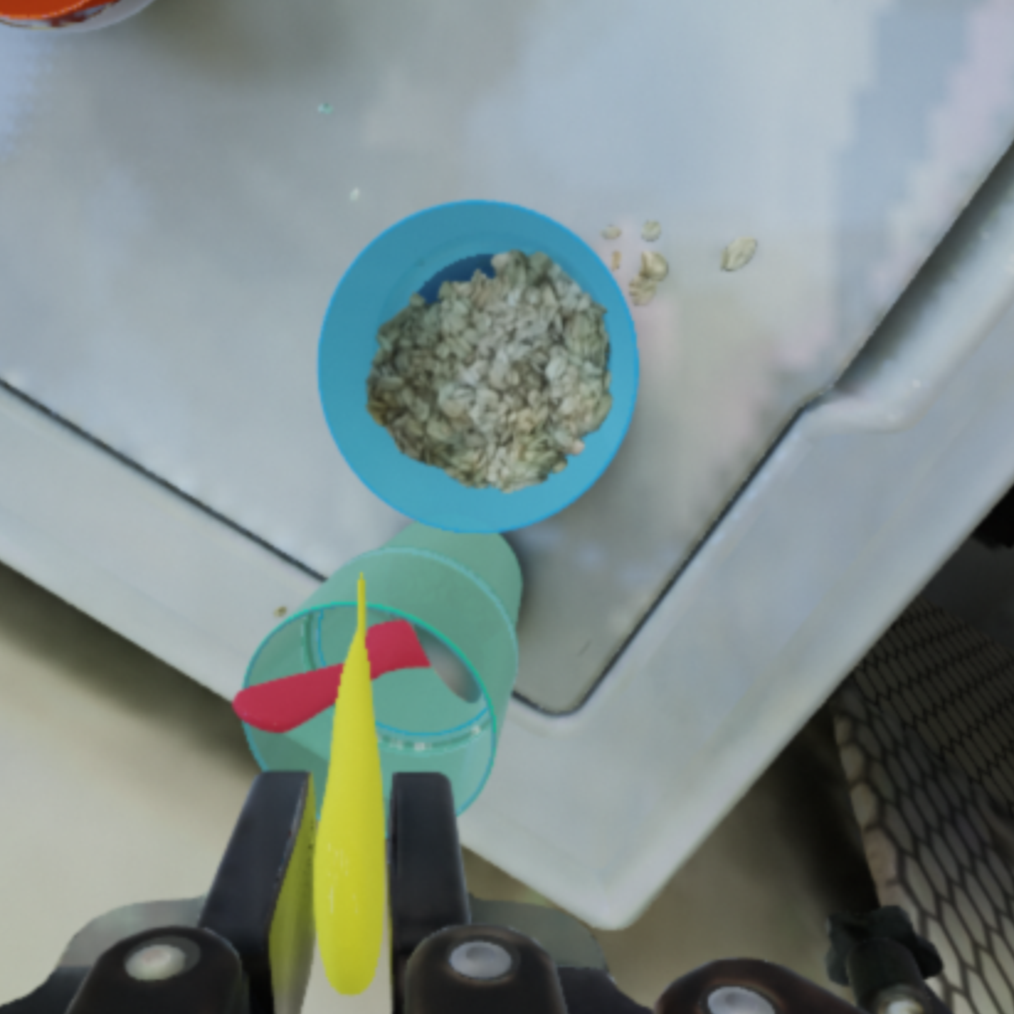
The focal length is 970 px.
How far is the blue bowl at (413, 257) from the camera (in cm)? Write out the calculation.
Real size ≈ 12.0 cm
Opposite edges: (478, 200), (478, 532)
Size in the image = 532 − 200 = 332 px
Distance = focal length × real size / size in the image = 970 × 12.0 / 332 = 35.1 cm
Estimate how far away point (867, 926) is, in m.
0.360
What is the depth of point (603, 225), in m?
0.367
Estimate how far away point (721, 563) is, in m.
0.409
